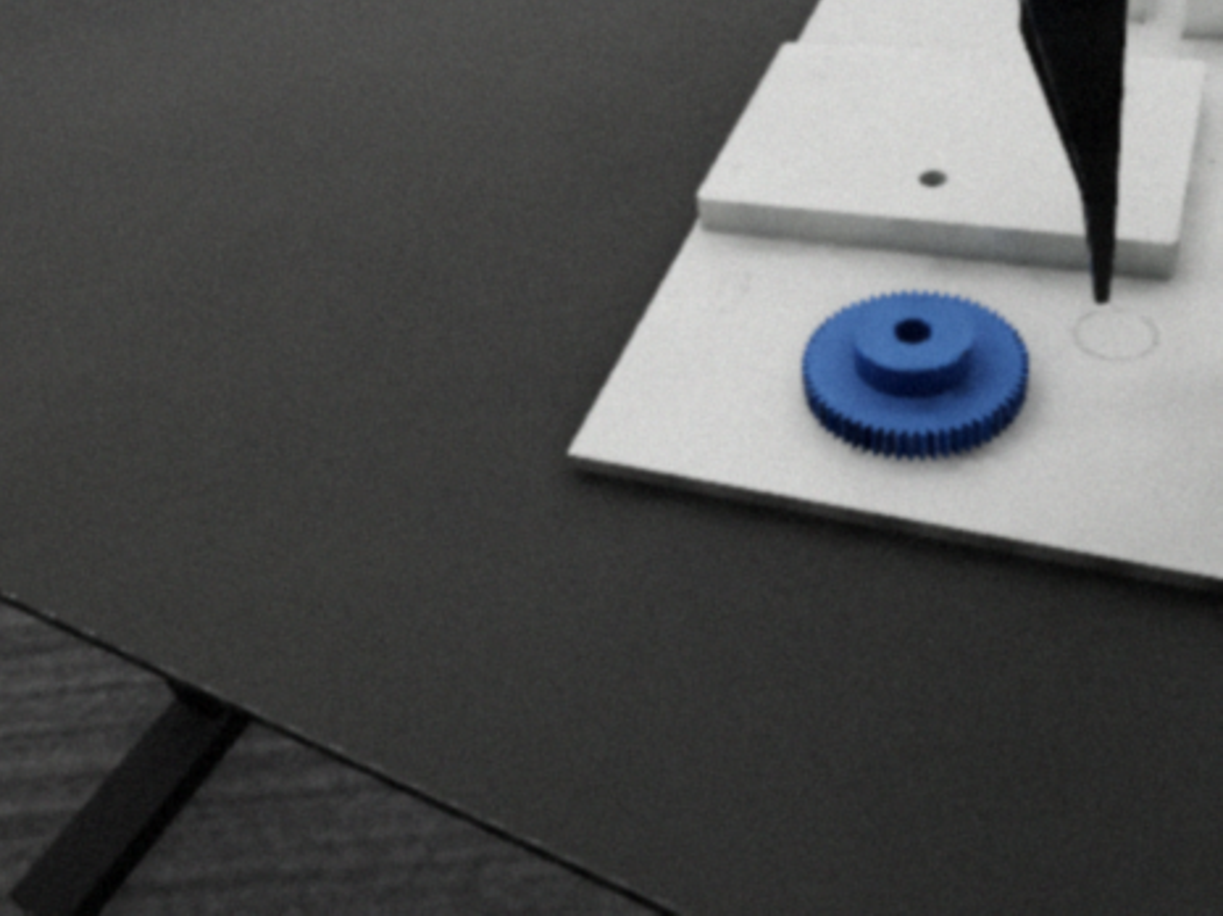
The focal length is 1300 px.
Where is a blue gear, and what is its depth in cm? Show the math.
Position in the image: (853, 388)
Edge pixels: (802, 375), (1027, 375)
Span in the image = 1027 − 802 = 225 px
Actual span ≈ 6.2 cm
Depth = focal length × actual span ÷ span in the image = 1300 × 6.2 ÷ 225 = 35.8 cm
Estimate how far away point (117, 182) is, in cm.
56.9
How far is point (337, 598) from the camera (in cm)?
37.2
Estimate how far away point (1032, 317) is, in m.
0.391
